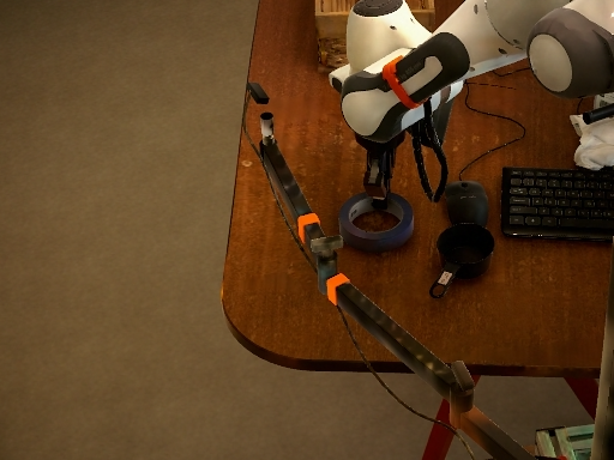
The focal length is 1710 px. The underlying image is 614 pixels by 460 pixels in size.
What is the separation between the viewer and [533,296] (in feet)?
7.899

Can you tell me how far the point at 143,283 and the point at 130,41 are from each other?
33.90 inches

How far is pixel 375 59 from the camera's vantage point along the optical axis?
7.608ft

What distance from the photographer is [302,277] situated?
245.0cm

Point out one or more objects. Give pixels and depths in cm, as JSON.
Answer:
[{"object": "black keyboard", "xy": [571, 206], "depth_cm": 251.8}, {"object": "blue tape roll", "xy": [403, 230], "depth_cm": 247.1}, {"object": "black cup", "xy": [473, 250], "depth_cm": 247.6}]

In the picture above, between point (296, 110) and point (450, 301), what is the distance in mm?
488

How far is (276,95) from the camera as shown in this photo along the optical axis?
2762mm

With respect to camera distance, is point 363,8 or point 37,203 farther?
point 37,203

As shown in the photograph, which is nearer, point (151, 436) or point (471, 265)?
point (471, 265)

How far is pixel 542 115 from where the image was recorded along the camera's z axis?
8.867ft

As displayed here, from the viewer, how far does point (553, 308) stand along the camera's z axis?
2389 millimetres

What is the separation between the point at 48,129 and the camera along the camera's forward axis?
3936mm

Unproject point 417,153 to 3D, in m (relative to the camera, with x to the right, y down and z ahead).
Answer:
(0.153, -0.105, 2.347)

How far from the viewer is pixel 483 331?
2361 mm

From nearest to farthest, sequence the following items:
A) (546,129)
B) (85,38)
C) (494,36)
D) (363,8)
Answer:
(494,36) → (363,8) → (546,129) → (85,38)

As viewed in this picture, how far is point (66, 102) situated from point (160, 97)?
0.721ft

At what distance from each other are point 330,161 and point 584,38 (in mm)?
807

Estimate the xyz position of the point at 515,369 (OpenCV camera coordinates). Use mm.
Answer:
(282, 190, 2315)
